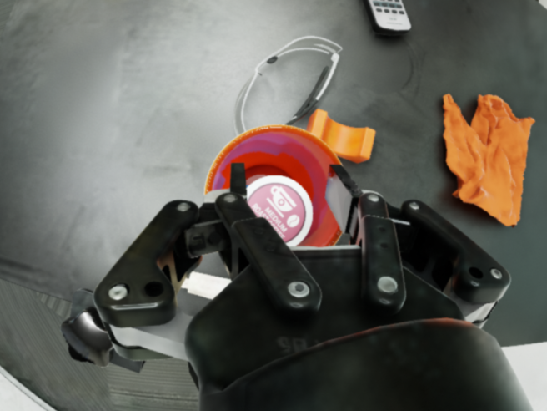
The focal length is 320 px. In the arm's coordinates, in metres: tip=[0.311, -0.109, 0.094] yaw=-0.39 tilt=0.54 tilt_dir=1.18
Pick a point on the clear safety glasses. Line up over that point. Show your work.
Clear safety glasses: at (239, 103)
Where the gripper would land: (277, 182)
Error right in the picture ≈ -0.023 m
Error up in the picture ≈ 0.074 m
Picture right, in the arm's axes = (cos(yaw), sin(yaw)) = (cos(-0.39), sin(-0.39)) = (0.925, -0.380)
Picture up, in the arm's axes = (-sin(yaw), cos(yaw)) = (0.380, 0.925)
Move = error right × picture right + error up × picture up = -0.023 × (0.925, -0.380) + 0.074 × (0.380, 0.925) = (0.007, 0.077) m
Goal = tip + move = (0.311, -0.109) + (0.007, 0.077) = (0.318, -0.032) m
Length of the move = √(0.007² + 0.077²) = 0.077 m
Already lined up (within 0.02 m)? 0.077 ≥ 0.02, so no
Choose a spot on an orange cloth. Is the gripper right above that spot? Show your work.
Orange cloth: at (499, 168)
Where the gripper would land: (277, 182)
Error right in the picture ≈ 0.282 m
Error up in the picture ≈ 0.027 m
Picture right, in the arm's axes = (cos(yaw), sin(yaw)) = (cos(-0.39), sin(-0.39)) = (0.925, -0.380)
Picture up, in the arm's axes = (-sin(yaw), cos(yaw)) = (0.380, 0.925)
Move = error right × picture right + error up × picture up = 0.282 × (0.925, -0.380) + 0.027 × (0.380, 0.925) = (0.271, -0.082) m
Goal = tip + move = (0.311, -0.109) + (0.271, -0.082) = (0.582, -0.191) m
Length of the move = √(0.271² + (-0.082)²) = 0.283 m
Lined up (within 0.02 m)? 0.283 ≥ 0.02, so no
